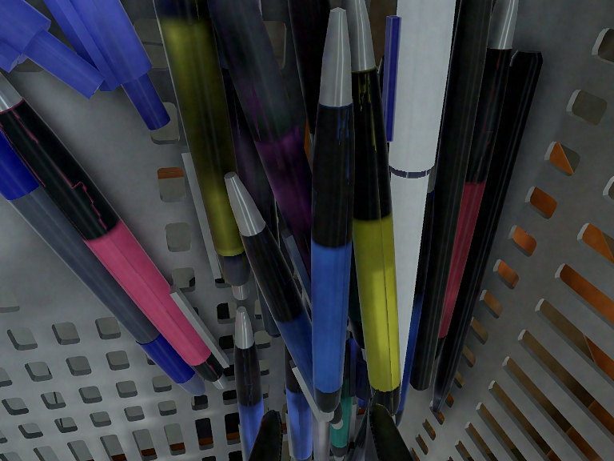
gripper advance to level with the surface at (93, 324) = 40 millimeters
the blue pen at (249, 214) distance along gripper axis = 32 millimeters
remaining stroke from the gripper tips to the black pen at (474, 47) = 50 millimeters
